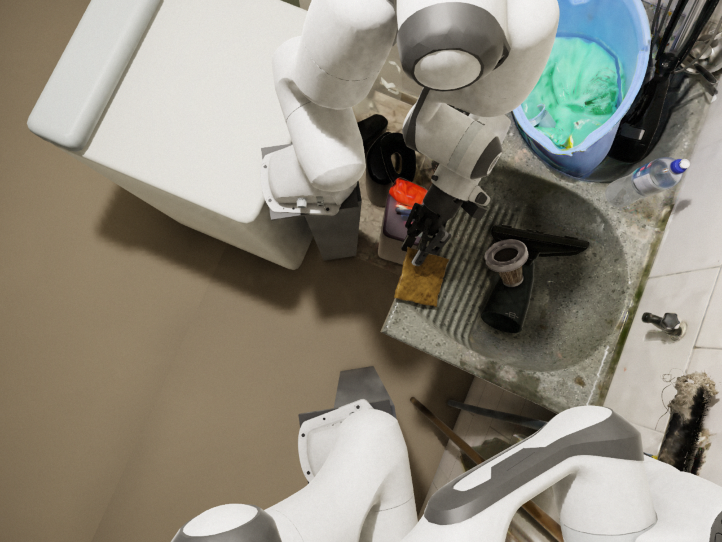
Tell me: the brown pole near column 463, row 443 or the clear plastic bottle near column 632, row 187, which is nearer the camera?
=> clear plastic bottle
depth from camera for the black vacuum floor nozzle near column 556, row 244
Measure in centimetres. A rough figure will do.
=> 121
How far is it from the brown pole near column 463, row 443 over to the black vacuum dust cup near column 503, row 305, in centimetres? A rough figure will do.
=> 49
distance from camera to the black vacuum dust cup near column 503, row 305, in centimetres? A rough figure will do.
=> 119
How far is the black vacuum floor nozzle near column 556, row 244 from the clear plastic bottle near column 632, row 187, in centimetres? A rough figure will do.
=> 23
